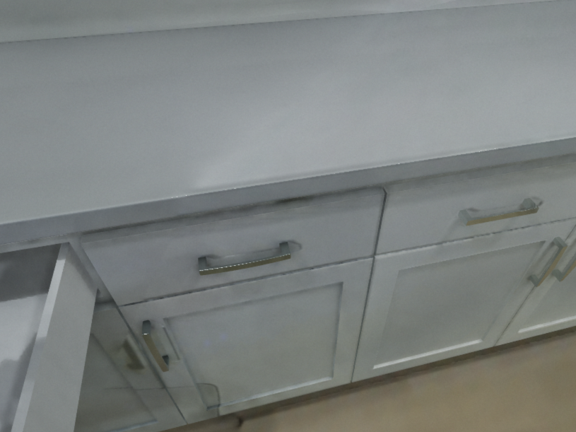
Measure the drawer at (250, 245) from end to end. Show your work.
Actual size ≈ 47.0 cm
Edge pixels: (96, 270), (378, 225)
Size in the image = √((378 - 96)² + (270 - 225)²) = 286 px
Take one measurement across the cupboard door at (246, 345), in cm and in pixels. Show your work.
Actual size ≈ 46.2 cm
Edge pixels: (153, 364), (361, 324)
Size in the image = √((361 - 153)² + (364 - 324)²) = 212 px
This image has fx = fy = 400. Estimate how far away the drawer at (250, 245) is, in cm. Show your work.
Depth = focal length · actual size / size in the image = 400 · 47.0 / 286 = 65.7 cm
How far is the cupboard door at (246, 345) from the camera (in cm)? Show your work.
Depth = focal length · actual size / size in the image = 400 · 46.2 / 212 = 87.2 cm
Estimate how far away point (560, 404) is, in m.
1.25
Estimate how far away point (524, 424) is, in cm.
120.4
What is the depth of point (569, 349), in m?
1.38
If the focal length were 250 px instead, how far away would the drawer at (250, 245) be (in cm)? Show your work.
Depth = focal length · actual size / size in the image = 250 · 47.0 / 286 = 41.1 cm
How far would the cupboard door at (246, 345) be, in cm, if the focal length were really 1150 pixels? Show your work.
Depth = focal length · actual size / size in the image = 1150 · 46.2 / 212 = 250.6 cm
